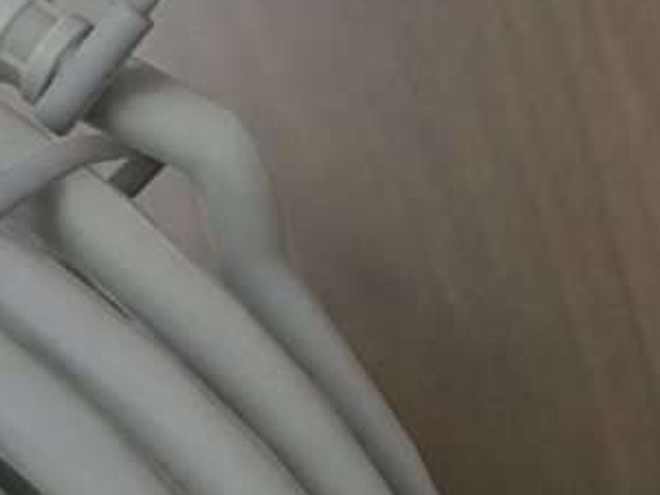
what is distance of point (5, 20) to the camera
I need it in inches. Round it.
About 3 inches
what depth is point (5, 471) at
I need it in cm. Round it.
About 7 centimetres
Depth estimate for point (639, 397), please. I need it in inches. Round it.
About 7 inches
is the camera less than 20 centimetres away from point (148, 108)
Yes
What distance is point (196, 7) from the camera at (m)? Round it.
About 0.18 metres
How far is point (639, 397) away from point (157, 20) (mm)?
About 86 millimetres
